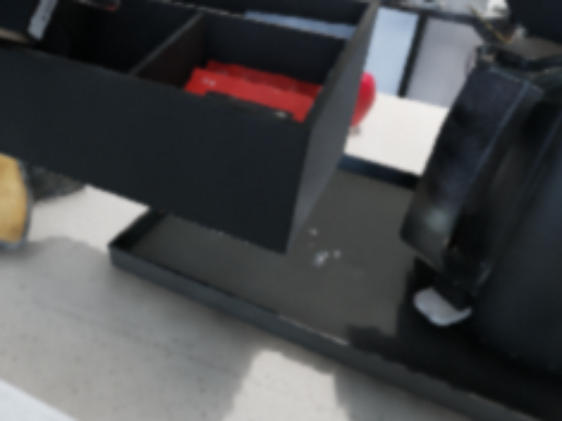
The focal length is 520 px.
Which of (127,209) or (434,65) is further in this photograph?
(434,65)

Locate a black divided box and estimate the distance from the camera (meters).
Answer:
[106,132], 0.218 meters

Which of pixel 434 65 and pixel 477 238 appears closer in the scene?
pixel 477 238

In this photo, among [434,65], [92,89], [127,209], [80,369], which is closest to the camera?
[92,89]

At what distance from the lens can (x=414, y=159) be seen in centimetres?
57.2

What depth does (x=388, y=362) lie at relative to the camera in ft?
0.99

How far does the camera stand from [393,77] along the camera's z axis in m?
1.82

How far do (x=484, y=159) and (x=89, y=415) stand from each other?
0.23 metres

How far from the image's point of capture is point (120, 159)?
0.22 metres

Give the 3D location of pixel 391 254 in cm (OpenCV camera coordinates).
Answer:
(8.0, 3.1, 41.2)

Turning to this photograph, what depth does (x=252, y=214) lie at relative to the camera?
213mm

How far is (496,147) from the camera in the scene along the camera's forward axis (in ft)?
0.83

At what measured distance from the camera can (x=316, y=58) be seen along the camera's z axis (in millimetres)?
252

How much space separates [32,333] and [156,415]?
89mm

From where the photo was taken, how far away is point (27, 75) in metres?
0.22

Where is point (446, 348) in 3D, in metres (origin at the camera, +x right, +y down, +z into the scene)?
(0.097, 0.081, 0.341)

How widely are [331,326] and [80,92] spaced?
20.9 centimetres

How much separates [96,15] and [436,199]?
21.0 centimetres
